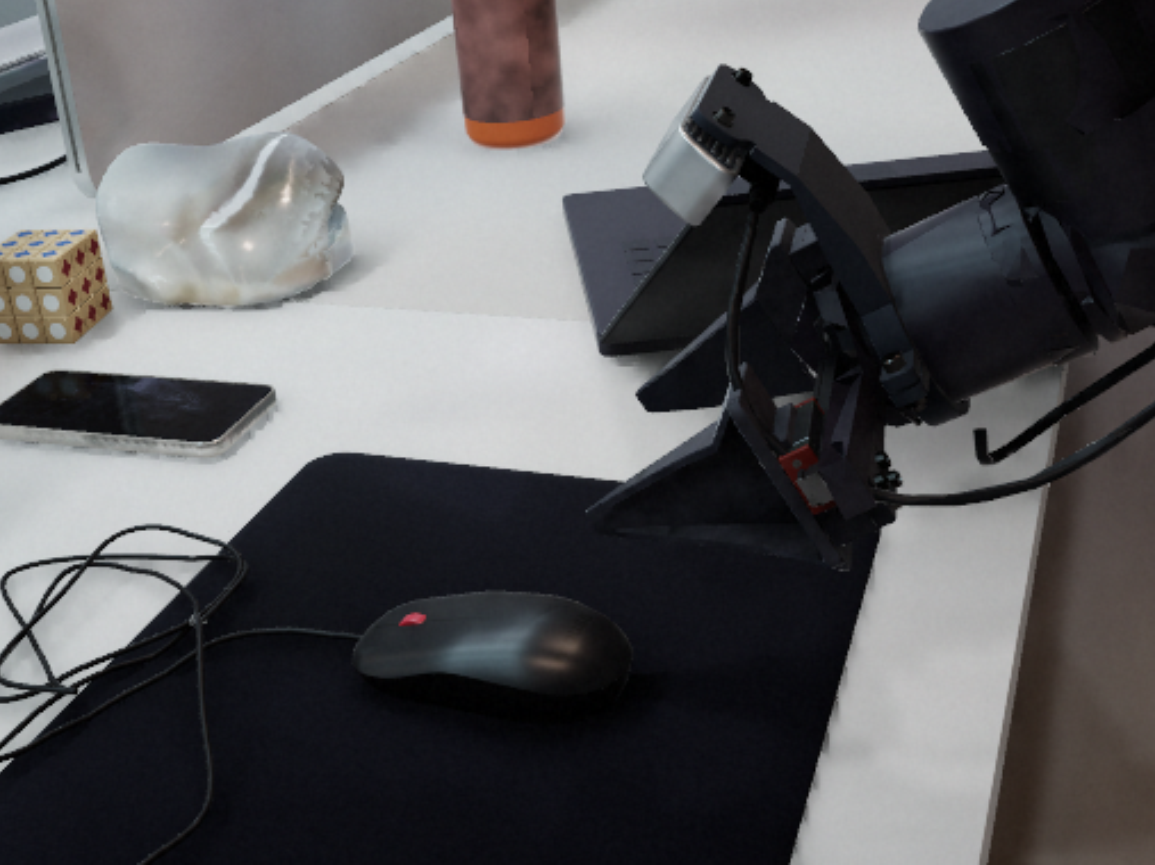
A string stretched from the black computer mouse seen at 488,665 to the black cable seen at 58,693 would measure 6.8 inches.
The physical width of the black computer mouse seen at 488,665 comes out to 1.9 inches.
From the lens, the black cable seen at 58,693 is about 23.7 inches away.
